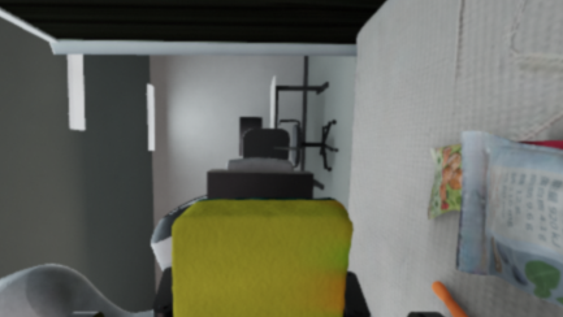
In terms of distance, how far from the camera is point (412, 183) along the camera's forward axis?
46.2 centimetres

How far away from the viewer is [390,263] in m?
0.520

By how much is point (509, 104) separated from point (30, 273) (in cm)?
57.0

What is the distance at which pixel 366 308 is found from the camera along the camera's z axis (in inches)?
6.55

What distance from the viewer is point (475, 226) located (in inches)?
10.05

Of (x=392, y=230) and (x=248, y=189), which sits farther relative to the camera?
(x=392, y=230)

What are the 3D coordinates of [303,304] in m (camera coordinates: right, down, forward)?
(0.007, 0.049, 0.096)

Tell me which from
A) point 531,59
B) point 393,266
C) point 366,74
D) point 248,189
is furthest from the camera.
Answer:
point 366,74

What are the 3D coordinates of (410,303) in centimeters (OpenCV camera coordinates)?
(18.8, 21.9, 45.2)

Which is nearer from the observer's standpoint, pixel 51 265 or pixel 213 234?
pixel 213 234

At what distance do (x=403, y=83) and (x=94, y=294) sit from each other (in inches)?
22.12

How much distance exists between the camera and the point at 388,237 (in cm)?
53.4

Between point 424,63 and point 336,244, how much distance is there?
0.426 meters

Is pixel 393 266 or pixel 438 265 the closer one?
pixel 438 265

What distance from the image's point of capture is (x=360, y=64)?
708mm

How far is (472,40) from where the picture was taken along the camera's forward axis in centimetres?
35.5

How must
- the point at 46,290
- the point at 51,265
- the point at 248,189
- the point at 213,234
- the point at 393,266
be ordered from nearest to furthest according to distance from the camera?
the point at 213,234, the point at 248,189, the point at 46,290, the point at 51,265, the point at 393,266

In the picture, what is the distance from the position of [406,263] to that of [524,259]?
0.307 metres

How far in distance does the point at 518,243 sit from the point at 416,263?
0.282 metres

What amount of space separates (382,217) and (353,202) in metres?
0.168

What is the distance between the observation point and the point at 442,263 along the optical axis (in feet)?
1.257

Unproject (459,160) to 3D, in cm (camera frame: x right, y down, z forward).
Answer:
(18.8, 0.4, 34.2)

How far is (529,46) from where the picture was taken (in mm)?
286
